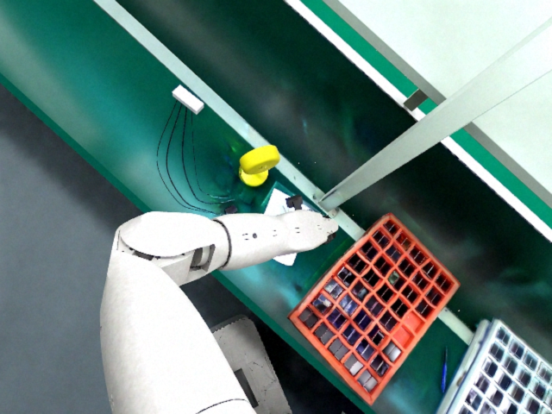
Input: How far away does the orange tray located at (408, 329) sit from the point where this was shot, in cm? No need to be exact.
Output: 103
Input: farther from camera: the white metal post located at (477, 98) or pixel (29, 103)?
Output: pixel (29, 103)
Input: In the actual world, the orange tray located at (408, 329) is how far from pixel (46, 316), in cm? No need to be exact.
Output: 158
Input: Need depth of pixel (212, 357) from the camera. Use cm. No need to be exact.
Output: 32
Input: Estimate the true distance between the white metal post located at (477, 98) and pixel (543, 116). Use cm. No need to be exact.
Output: 23
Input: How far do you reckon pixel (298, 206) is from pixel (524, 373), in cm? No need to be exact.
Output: 93
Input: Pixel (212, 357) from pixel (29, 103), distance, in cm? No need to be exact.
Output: 106
